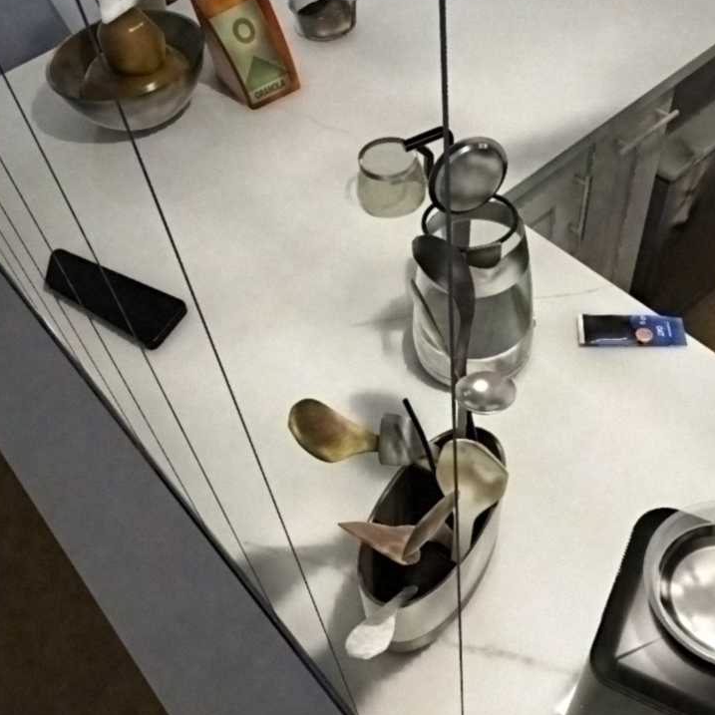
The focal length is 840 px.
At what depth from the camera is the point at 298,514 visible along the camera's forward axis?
1.003 m

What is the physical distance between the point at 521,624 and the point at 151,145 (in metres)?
1.030

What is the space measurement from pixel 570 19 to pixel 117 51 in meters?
0.824

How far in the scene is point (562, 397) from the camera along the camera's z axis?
106.4cm

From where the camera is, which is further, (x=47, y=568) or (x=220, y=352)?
(x=47, y=568)

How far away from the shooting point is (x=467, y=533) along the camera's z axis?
0.859m

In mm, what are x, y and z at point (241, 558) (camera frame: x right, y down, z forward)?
(-135, 235, 975)

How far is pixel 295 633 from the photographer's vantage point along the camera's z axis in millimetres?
914

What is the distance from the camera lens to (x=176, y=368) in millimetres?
1161

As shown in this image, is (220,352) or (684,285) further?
(684,285)

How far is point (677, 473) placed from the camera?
0.982 metres

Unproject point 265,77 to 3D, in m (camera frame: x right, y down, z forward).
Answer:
(-0.161, -0.492, 1.482)

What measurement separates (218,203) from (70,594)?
1.100m

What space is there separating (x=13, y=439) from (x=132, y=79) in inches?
26.37

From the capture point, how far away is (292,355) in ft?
3.782

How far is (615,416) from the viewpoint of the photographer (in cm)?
103.8

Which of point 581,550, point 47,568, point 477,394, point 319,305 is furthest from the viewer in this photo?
point 47,568

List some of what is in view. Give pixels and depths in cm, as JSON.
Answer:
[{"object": "orange granola bag", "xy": [263, 48], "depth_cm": 145.9}, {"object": "small glass jug", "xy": [404, 187], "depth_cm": 125.1}]
